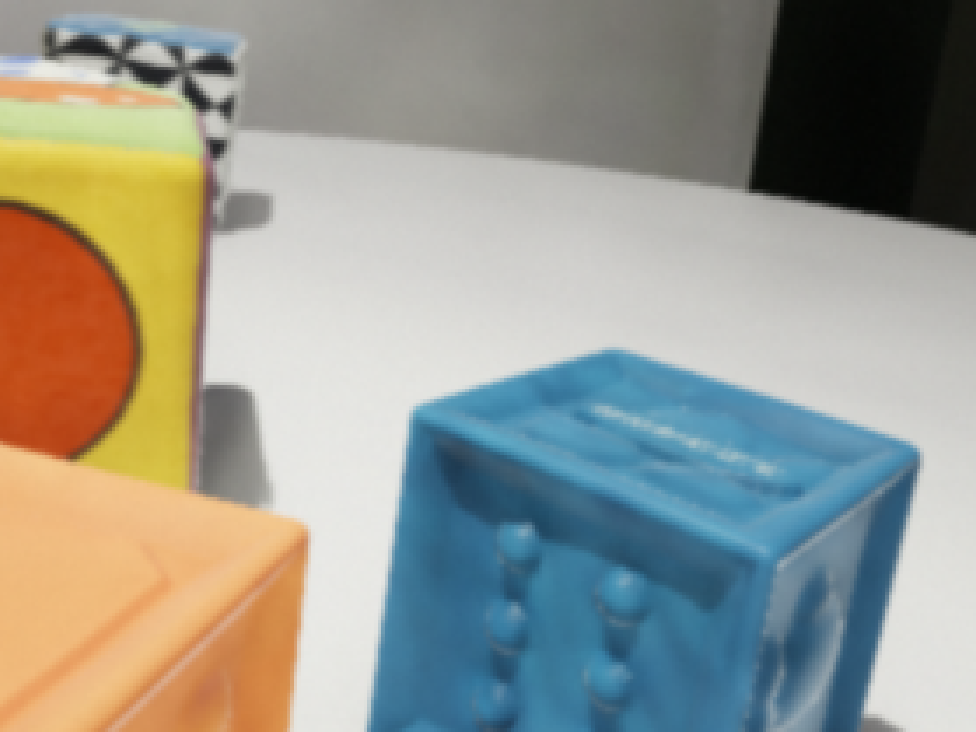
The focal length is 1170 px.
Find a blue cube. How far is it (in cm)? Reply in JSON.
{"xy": [683, 649], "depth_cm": 14.1}
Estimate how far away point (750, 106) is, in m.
1.147
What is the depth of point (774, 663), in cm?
14.5
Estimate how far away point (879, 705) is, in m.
0.202
